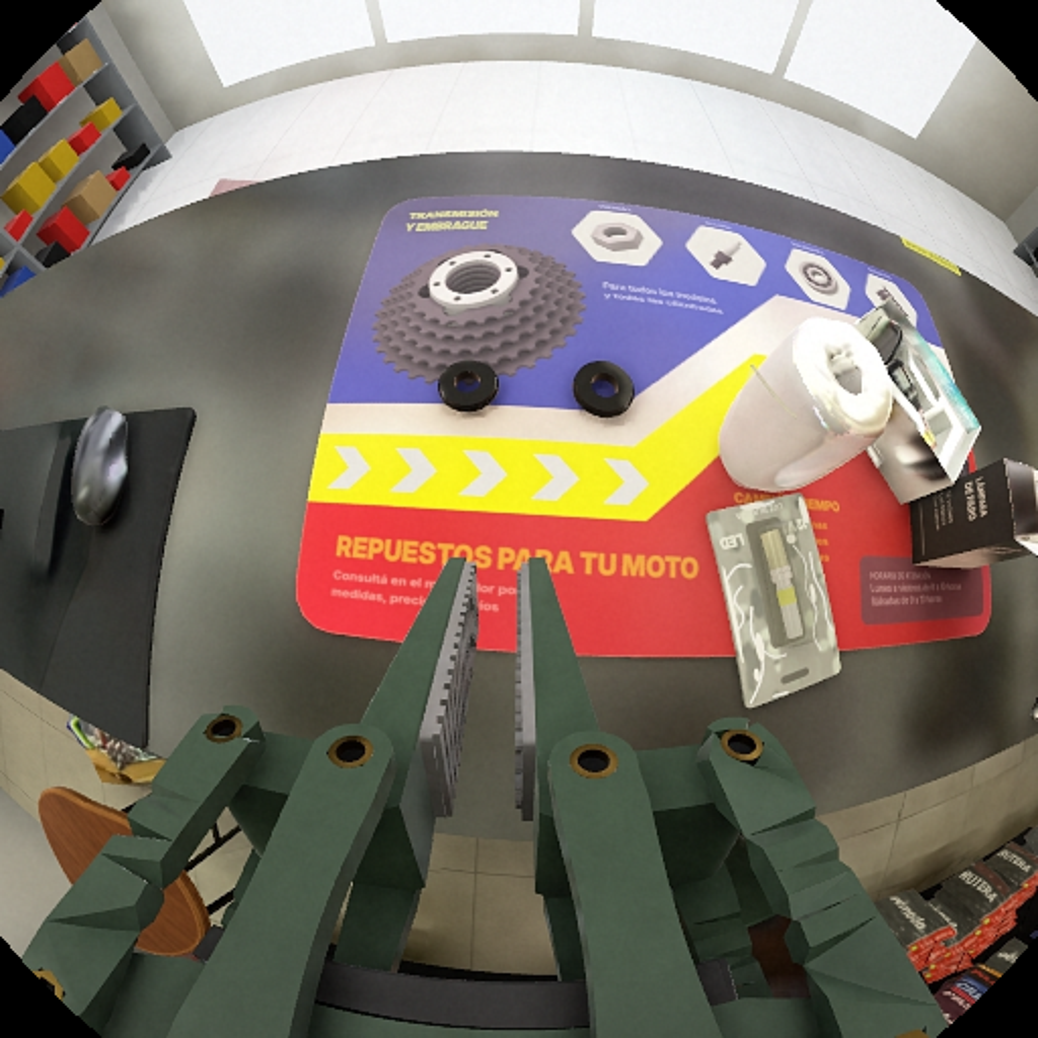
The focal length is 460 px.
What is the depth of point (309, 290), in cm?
33.7
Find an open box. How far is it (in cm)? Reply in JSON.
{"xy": [903, 455], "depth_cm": 25.9}
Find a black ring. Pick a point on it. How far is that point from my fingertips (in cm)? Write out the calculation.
Where the fingertips would meet: pixel (497, 600), depth: about 12.6 cm
Black ring: pixel (615, 378), depth: about 29.6 cm
Ahead = object depth - fingertip depth = 29.6 - 12.6 = 17.0 cm
Right of the fingertips: about 7.1 cm
Down from the fingertips: about -11.8 cm
Straight-line distance = sqrt(ahead^2 + right^2 + down^2) = sqrt(17.0^2 + 7.1^2 + (-11.8)^2) = 21.9 cm
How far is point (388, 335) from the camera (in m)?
0.320
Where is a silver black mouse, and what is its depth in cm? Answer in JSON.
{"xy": [98, 461], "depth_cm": 26.9}
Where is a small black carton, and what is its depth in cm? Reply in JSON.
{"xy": [966, 524], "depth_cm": 21.6}
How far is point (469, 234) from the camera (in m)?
0.343
